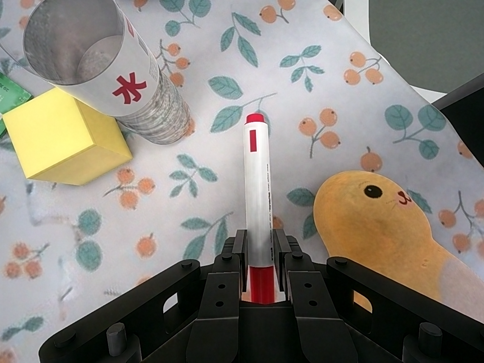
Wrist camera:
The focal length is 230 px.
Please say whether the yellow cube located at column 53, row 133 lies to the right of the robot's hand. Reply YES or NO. NO
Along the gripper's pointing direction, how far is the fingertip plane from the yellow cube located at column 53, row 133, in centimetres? Roughly 7.0 cm
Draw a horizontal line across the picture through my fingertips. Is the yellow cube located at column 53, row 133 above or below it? Above
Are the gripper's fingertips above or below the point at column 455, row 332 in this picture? Above
